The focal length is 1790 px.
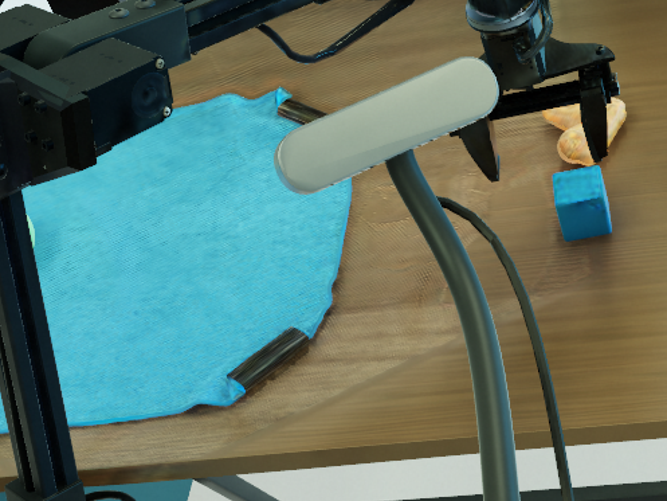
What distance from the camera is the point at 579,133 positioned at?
1.076 meters

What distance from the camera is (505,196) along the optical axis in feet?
3.554

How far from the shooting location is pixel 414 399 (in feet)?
3.221

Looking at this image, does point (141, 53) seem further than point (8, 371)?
No

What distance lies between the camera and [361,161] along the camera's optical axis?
2.222 ft

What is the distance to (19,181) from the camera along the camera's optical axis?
75.3cm

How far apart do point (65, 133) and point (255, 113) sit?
19.72 inches

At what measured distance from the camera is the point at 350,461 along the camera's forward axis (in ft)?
3.208

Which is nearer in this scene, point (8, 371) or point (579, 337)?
point (8, 371)

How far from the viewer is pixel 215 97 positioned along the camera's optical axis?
49.02 inches

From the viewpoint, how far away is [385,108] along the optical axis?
0.678 m

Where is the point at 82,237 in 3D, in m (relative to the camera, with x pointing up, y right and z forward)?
(0.009, -0.161, 1.168)

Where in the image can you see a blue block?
[581,188]

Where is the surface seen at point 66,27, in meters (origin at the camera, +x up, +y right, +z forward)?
(0.095, -0.114, 0.773)

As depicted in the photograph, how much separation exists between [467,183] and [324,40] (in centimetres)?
20.9

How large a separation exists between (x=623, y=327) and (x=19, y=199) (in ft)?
1.201

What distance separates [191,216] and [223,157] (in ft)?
0.186

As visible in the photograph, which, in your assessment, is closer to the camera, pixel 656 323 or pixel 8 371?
pixel 8 371
